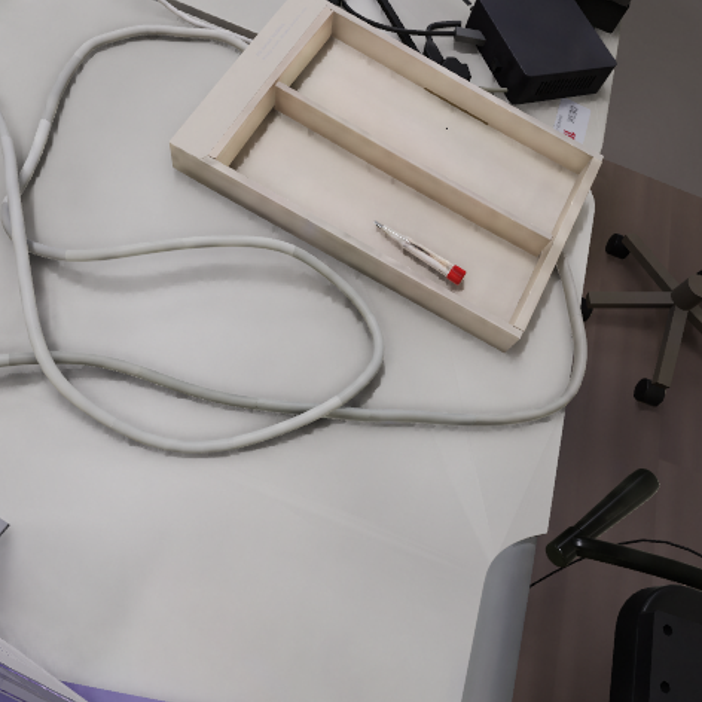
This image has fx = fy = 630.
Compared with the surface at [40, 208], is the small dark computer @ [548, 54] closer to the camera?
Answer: No
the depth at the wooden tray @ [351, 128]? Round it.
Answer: 0.47 metres
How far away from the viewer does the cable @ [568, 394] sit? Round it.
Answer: 0.44 metres
